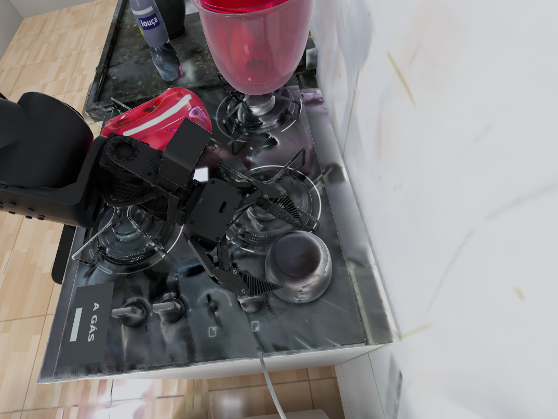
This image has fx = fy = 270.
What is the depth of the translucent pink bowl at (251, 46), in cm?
47.5
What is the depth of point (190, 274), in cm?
46.0
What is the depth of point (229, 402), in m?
1.200
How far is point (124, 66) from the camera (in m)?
0.784
